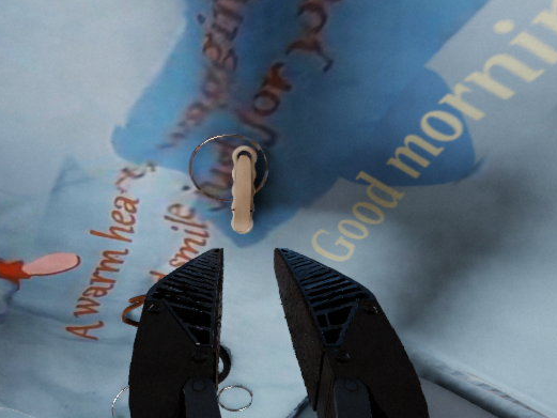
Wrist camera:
1. Is it the surface at 72,41 or the white hair clip seen at 241,176 that's closer to the camera? Return JSON.
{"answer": "surface at 72,41"}
2. Out of the surface at 218,53 and the surface at 130,371, which one is the farther away? Return JSON.
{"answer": "surface at 218,53"}
3. Which sits in front relative to the camera, the surface at 355,298 or the surface at 504,417? Return JSON.
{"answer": "surface at 355,298"}
4. Tell me the distance between the surface at 107,276 and the white hair clip seen at 241,176. Answer in inches. Return JSON.
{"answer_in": 4.9}
5. In this picture, how far from the camera is the surface at 211,209? Answer in inches. Return JSON.
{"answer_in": 8.3}
